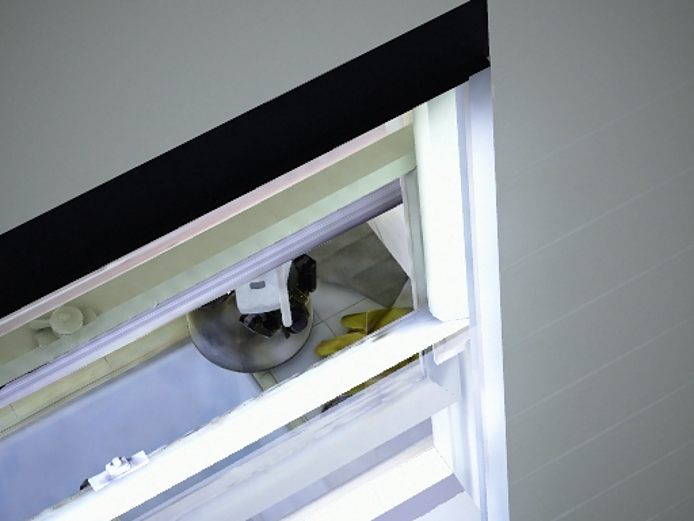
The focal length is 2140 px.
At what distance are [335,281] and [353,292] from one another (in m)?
0.03

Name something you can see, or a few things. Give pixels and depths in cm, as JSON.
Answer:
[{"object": "window sash", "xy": [114, 308], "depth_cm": 209.6}]

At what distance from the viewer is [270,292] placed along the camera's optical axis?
2.88m

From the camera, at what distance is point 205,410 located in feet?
11.00

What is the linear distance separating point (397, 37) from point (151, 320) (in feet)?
1.62

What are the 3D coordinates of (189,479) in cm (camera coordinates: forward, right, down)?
(331.0, -24.4, 33.8)

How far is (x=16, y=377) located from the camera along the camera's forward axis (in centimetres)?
209.9

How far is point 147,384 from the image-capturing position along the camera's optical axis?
3.25m

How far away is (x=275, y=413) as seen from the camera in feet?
7.52

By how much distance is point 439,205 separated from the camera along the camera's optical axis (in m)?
2.18

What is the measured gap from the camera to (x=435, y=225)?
7.236 ft

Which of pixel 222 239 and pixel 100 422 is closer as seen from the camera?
pixel 222 239

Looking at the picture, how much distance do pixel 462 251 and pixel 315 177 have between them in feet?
0.65

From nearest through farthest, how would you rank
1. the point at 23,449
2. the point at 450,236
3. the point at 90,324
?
the point at 90,324 → the point at 450,236 → the point at 23,449

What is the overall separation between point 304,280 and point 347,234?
253mm

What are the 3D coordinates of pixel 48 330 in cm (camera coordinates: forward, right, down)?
(207.9, -29.0, 6.8)

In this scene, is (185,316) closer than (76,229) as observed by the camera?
No

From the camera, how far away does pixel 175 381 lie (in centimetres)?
328.3
